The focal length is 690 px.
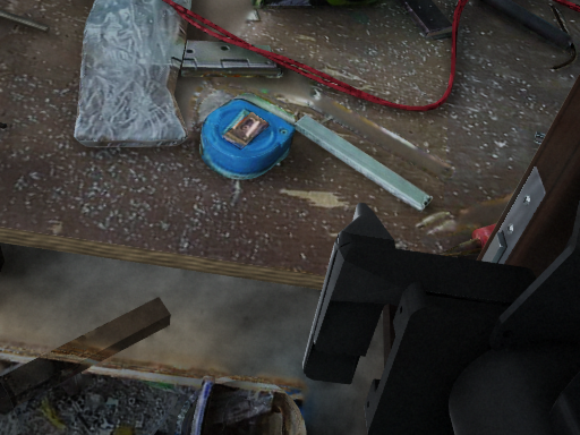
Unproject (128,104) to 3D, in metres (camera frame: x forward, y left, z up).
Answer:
(0.465, 0.109, 0.076)

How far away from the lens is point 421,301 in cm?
21.4

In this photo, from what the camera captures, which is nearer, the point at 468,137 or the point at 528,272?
the point at 528,272

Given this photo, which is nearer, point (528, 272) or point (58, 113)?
point (528, 272)

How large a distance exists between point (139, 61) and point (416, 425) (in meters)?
0.352

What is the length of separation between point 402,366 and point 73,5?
43.7cm

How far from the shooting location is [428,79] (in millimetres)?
566

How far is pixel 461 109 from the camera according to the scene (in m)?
0.551

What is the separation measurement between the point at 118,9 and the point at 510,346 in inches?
16.47

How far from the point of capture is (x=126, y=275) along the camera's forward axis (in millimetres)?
1345

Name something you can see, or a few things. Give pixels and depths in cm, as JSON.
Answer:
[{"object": "red cord", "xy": [426, 108], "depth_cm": 53.5}, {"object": "plastic sleeve", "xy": [120, 104], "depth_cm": 46.3}, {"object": "grey hinge", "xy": [211, 53], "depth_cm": 53.0}, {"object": "blue tape measure", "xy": [254, 139], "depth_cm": 45.9}, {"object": "dark grey bar", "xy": [429, 20], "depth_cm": 60.2}, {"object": "pale strip", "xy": [391, 181], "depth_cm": 48.2}]

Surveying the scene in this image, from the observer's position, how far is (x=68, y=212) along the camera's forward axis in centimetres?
42.7

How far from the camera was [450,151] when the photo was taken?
520 mm

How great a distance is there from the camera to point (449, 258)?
0.234 meters

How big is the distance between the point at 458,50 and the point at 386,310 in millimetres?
725

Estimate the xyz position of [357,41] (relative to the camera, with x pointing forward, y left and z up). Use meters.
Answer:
(0.579, -0.057, 0.149)

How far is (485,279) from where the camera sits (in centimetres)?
23.1

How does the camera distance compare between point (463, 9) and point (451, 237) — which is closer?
point (451, 237)
